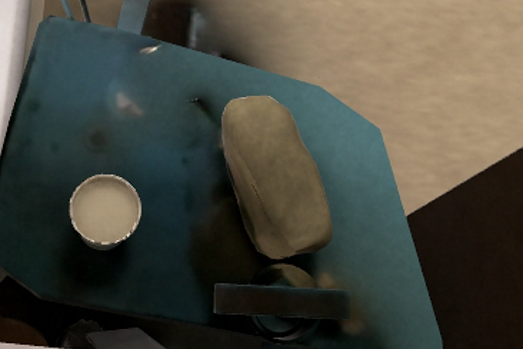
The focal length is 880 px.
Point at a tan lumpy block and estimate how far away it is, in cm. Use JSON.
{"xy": [267, 142], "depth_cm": 78.8}
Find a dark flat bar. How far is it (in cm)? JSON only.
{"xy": [250, 302], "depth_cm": 78.6}
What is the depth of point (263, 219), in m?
0.78
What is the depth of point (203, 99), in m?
0.88
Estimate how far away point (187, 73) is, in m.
0.89
